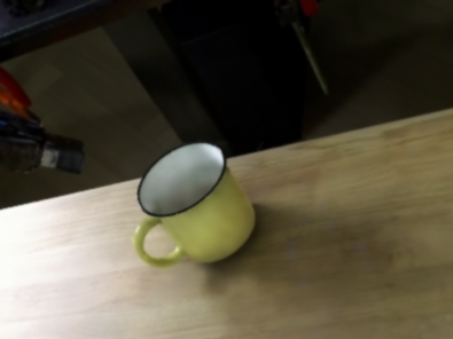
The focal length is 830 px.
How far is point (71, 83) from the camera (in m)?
2.670
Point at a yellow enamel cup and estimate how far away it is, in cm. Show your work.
Pixel: (215, 196)
Endpoints: (133, 236), (239, 183)
Size in pixels = sqrt((239 - 133)**2 + (236 - 183)**2) = 119 px
Actual size ~ 11.4 cm
Depth = focal length * actual size / size in pixels = 830 * 11.4 / 119 = 79.5 cm
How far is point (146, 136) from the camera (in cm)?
228.7
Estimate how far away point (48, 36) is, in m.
1.112
